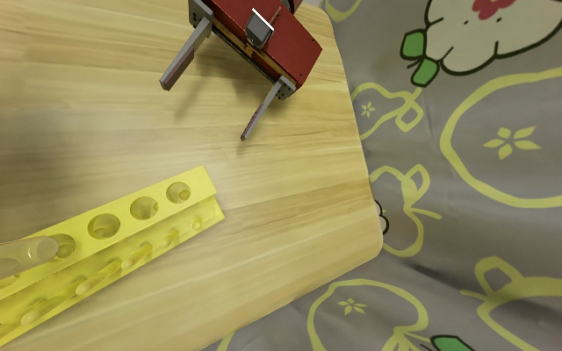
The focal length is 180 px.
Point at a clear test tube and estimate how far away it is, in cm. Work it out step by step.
Location: (45, 247)
Endpoints: (25, 238), (31, 268)
Apparent size = sqrt((31 - 25)^2 + (268 - 238)^2) = 31 px
True size ≈ 1.8 cm
Depth = focal length * true size / apparent size = 180 * 1.8 / 31 = 10.5 cm
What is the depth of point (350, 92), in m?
0.42
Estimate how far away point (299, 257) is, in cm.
31.3
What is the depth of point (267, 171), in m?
0.31
